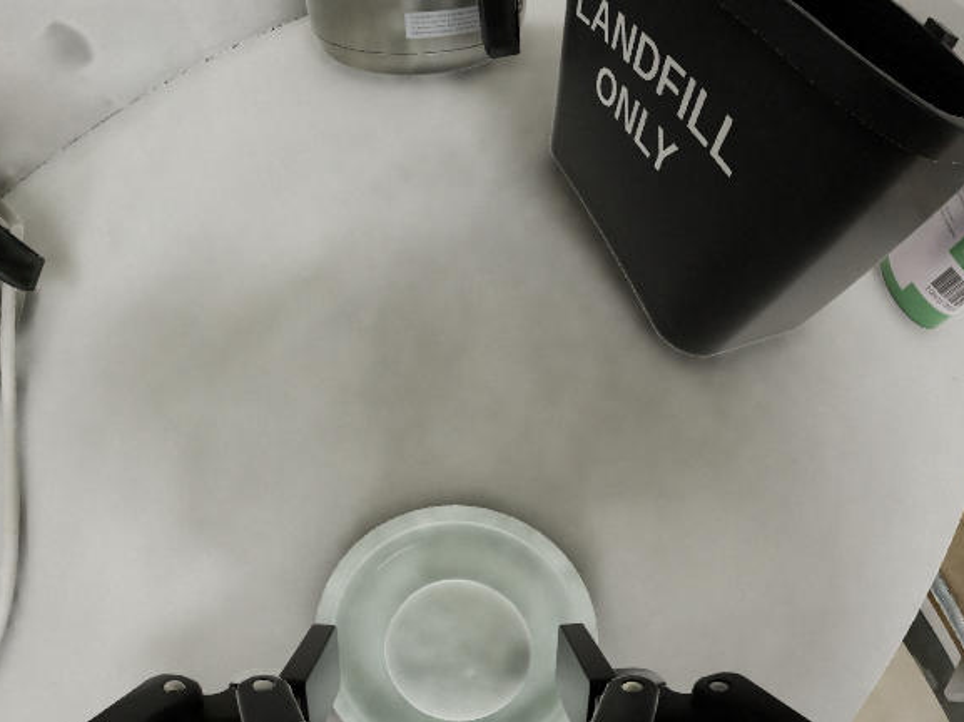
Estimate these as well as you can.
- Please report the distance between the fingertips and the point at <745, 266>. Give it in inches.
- 6.3in
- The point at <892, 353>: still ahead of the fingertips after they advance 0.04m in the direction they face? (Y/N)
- Y
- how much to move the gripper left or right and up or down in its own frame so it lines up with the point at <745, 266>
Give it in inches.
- Right 4.1in and up 4.8in
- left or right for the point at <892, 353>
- Right
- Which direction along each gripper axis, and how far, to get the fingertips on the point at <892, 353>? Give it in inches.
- Right 10.7in, up 4.2in and forward 3.4in
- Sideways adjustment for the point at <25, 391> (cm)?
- Left 23.6cm
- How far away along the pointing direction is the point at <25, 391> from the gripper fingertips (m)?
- 0.078m
